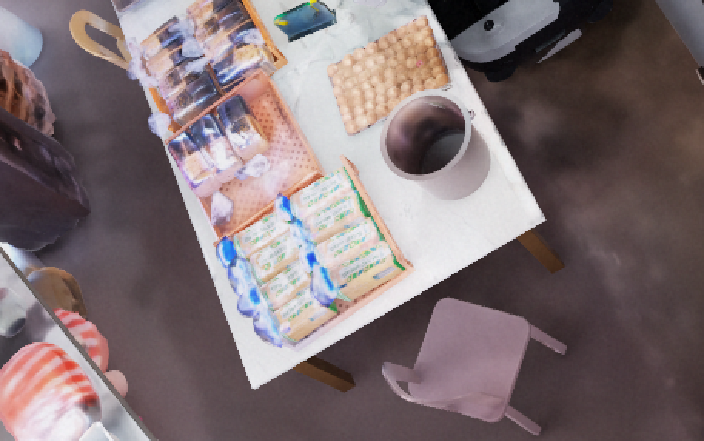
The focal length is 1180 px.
<question>How far away does the orange crate at x=284, y=176 sit from the point where this was shot?
a) 8.3 metres b) 15.2 metres c) 4.5 metres</question>
<answer>c</answer>
<question>How far away does the large cylindrical container at x=452, y=144 sit from the point where this was shot?
a) 2.1 metres b) 4.2 metres c) 8.5 metres d) 1.0 metres</question>
<answer>b</answer>
<question>How far away does point x=590, y=25 sit from the point where this was shot?
a) 4.9 metres b) 2.9 metres</question>
<answer>a</answer>
<question>How far away does the mauve chair at x=473, y=366 sit from the point where this was shot?
a) 8.8 metres b) 18.6 metres c) 4.2 metres</question>
<answer>c</answer>
<question>How far away does the wrapped loaves at x=296, y=312 sit from the point where this was shot?
a) 4.2 metres b) 2.7 metres</question>
<answer>a</answer>
<question>How far away does point x=465, y=430 sit from the point where this was shot?
a) 4.6 metres b) 3.3 metres</question>
<answer>a</answer>
<question>depth of point x=373, y=236
a) 1.1 metres b) 2.1 metres c) 4.1 metres d) 0.6 metres</question>
<answer>c</answer>
<question>From the camera, how far is point x=438, y=350?
a) 4.3 metres b) 2.2 metres c) 1.1 metres</question>
<answer>a</answer>
